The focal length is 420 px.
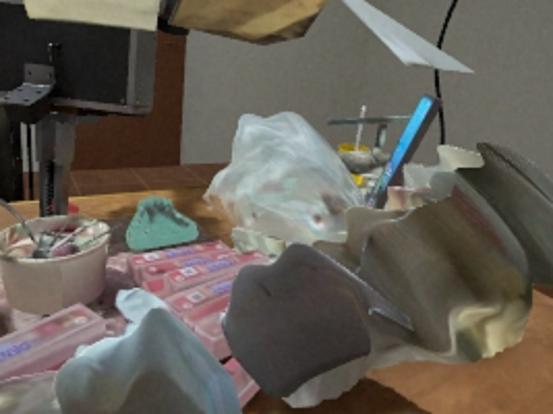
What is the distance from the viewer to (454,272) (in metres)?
0.276

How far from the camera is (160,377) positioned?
0.605ft

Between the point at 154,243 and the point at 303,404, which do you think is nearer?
the point at 303,404

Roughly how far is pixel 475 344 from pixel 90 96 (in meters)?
0.350

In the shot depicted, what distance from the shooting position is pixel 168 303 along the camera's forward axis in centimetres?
28.6

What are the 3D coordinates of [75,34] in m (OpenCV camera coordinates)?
(-0.160, -0.141, 0.321)

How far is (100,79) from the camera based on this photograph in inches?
12.95

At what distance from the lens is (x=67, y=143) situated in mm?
365

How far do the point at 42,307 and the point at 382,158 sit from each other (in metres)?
0.726

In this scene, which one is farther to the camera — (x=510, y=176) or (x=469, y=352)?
(x=510, y=176)

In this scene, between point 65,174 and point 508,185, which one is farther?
point 65,174

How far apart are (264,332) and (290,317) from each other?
1.5 cm

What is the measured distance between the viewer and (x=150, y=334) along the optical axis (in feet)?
0.661

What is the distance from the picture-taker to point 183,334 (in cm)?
20.4

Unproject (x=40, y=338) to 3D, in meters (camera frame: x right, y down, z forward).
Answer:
(-0.122, 0.067, 0.221)

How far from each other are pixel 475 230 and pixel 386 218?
0.212 ft

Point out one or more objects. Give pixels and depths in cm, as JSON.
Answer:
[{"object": "pale blue plaster cast", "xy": [168, 408], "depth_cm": 17.6}]

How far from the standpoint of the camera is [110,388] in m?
0.185
